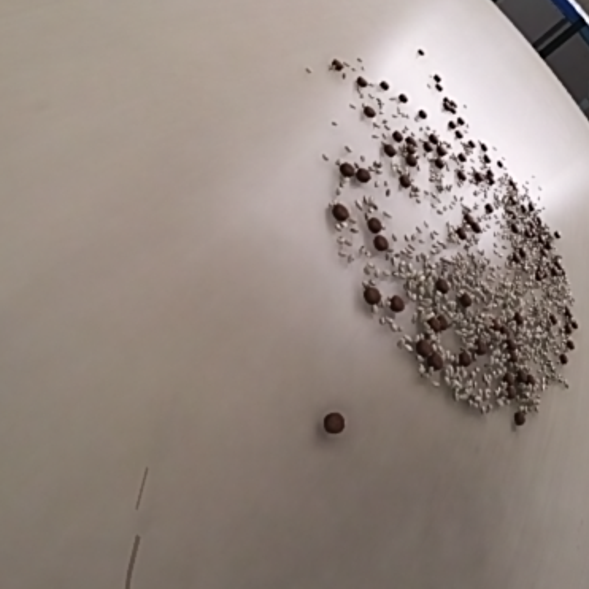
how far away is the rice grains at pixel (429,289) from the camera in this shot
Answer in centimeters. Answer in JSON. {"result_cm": 20.0}
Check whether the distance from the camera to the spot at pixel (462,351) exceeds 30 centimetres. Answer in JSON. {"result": false}
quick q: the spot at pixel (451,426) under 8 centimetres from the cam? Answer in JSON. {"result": false}
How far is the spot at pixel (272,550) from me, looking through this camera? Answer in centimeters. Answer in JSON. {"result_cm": 12.0}
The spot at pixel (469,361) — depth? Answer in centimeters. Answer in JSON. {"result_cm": 19.6}
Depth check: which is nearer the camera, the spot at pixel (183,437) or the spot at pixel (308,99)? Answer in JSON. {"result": "spot at pixel (183,437)"}
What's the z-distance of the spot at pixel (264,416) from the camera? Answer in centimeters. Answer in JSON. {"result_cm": 13.6}
